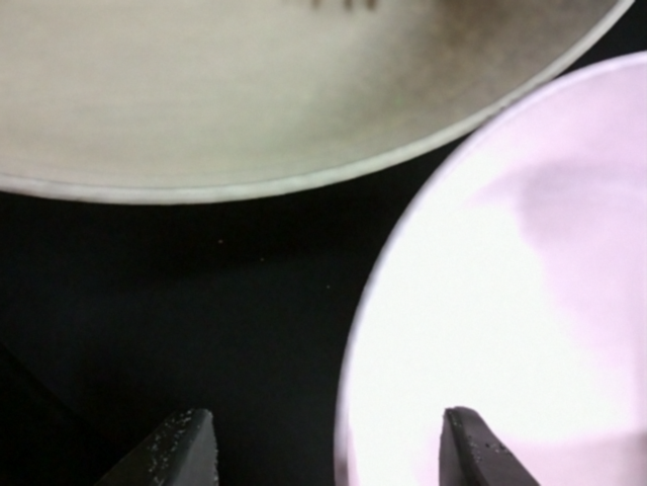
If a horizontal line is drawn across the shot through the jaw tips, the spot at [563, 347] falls above it.
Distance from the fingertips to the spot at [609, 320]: 83 millimeters.
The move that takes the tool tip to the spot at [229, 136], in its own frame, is 20 millimeters left, 30 millimeters up and 47 millimeters forward.
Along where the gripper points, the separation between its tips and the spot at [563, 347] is 49 millimeters.
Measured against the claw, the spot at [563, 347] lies right.
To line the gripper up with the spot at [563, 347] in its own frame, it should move 51 millimeters right and 18 millimeters down.
